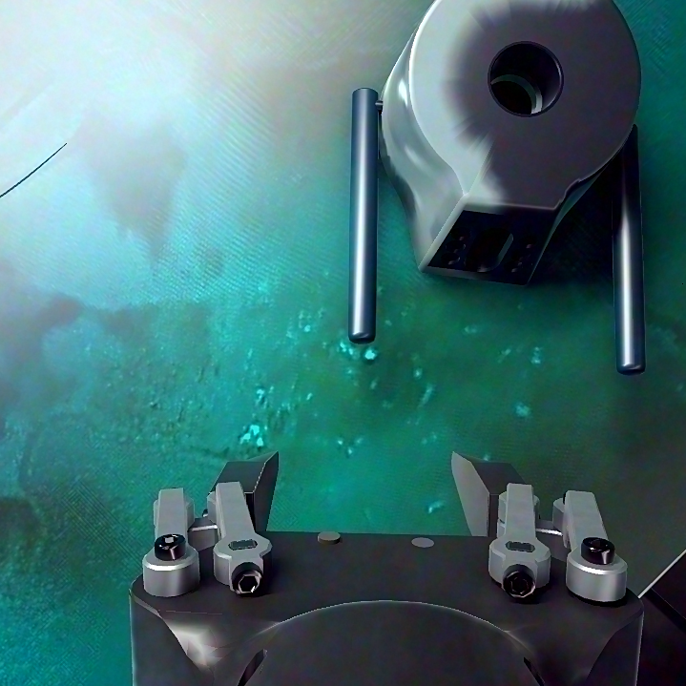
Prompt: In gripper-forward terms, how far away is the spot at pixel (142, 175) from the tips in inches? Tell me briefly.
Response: 5.5 inches more.

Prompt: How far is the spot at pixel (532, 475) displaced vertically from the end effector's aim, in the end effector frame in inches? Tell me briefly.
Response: The spot at pixel (532, 475) is 1.9 inches down.

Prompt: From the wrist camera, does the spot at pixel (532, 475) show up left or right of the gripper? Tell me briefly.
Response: From what I can see, right.

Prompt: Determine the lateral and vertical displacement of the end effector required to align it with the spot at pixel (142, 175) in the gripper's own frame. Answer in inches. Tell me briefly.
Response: It's 4.7 inches left and 4.6 inches up.

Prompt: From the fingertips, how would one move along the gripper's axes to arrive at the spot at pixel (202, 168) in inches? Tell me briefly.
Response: You'd move 3.4 inches left, 4.7 inches up and 5.6 inches forward.

